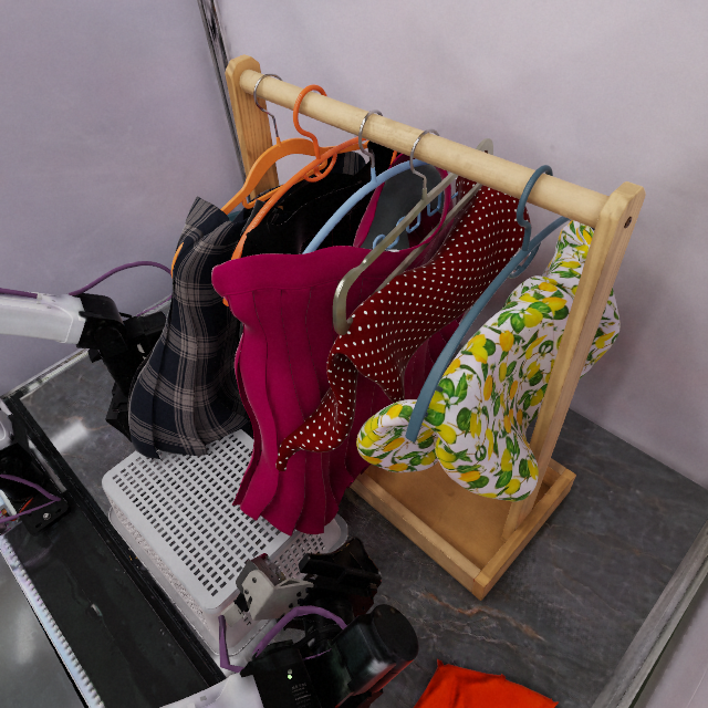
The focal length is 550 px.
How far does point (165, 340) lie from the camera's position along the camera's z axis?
2.575 ft

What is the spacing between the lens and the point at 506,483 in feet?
1.966

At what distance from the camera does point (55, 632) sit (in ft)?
2.685

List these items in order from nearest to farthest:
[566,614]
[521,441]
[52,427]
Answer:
1. [521,441]
2. [566,614]
3. [52,427]

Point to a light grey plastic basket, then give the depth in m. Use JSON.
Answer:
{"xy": [175, 583], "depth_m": 0.811}

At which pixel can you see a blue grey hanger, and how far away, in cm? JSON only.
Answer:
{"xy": [445, 360], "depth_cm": 50.9}

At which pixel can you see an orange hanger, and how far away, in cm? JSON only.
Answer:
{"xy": [259, 165], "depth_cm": 74.8}

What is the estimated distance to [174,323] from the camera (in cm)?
77.4

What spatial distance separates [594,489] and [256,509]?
54.7 centimetres

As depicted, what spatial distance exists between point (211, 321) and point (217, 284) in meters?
0.223

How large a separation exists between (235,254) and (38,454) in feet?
2.128

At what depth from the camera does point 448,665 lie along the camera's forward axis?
73.4 centimetres

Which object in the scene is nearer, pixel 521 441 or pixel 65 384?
pixel 521 441

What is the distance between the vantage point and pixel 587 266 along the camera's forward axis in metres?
0.478

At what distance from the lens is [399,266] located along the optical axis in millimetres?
627

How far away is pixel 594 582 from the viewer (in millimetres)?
804

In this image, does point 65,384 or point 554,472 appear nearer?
point 554,472

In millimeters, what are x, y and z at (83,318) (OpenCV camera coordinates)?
(-387, -51, 793)

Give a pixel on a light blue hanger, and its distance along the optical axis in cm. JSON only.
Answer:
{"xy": [356, 197], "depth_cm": 64.2}

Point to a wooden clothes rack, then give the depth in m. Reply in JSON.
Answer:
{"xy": [493, 526], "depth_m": 0.866}

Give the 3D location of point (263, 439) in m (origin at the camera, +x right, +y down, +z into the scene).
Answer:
(-0.112, 0.106, 0.685)

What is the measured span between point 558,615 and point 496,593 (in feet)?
0.285
